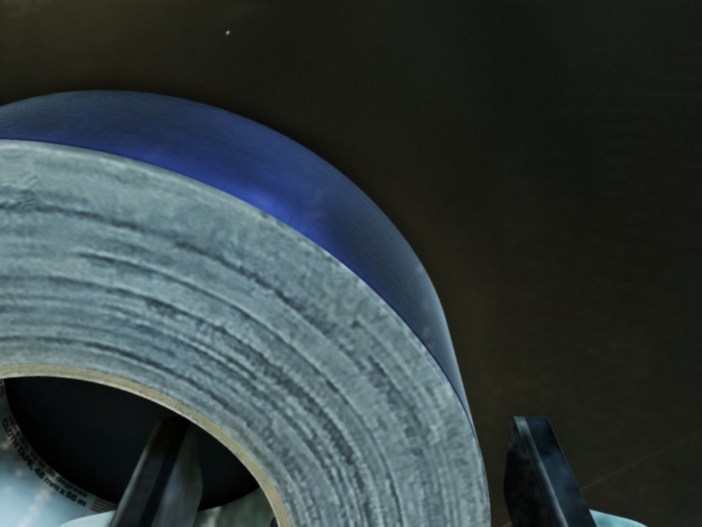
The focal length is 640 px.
Q: How much do I need to move up or down, in my own frame, to center the gripper on the surface at <523, 55>? [cm] Number only. Count down as positive.
A: -7.9
Q: How much do I need to move up or down, in my own frame, to center the gripper on the surface at <624, 114>? [cm] Number only. Positive means down.
A: -6.8
Q: Does the surface at <523, 55> sit on the left-hand side of the gripper in this picture? True or false?
A: false
Q: how far is the surface at <85, 425> off the gripper centerline, left or right? [cm] Number only. Use signs: + is right.
A: -7.1
Q: What's the lateral misalignment of the surface at <624, 114> relative to the jaws? [cm] Number only. Use signs: + is right.
A: +5.7
